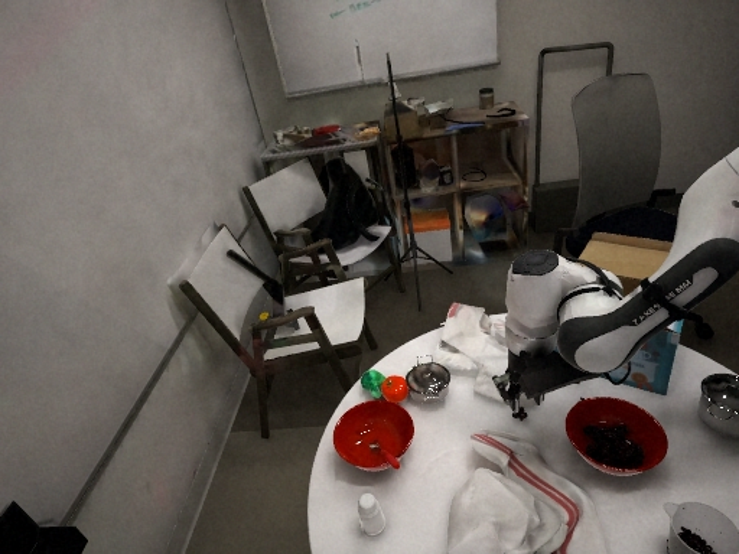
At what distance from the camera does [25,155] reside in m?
1.138

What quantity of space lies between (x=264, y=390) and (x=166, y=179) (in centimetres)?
87.1

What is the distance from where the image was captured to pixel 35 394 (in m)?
1.094

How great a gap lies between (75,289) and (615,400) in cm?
130.7

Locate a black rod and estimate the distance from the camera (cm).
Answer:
[279,296], 205.9 cm

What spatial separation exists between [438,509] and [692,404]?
0.545 meters

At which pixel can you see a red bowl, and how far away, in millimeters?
(371, 424), 1000 millimeters

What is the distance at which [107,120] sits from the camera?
1456 mm

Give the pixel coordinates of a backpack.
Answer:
(344,205)

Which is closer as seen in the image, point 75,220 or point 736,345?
point 75,220

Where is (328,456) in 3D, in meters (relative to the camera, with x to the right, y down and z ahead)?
(-0.084, 0.366, 0.967)

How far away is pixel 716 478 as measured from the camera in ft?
2.633

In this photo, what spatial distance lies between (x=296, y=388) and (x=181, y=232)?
873mm

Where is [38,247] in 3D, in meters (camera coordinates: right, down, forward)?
(-0.801, -0.072, 1.147)

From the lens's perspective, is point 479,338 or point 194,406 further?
point 194,406

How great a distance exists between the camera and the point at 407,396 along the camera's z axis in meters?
1.069

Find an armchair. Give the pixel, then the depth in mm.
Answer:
(341, 323), 1917 mm

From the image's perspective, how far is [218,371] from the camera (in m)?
2.023

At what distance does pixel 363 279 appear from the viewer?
6.797 ft

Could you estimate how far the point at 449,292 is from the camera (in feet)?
8.683

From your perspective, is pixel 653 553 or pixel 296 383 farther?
pixel 296 383
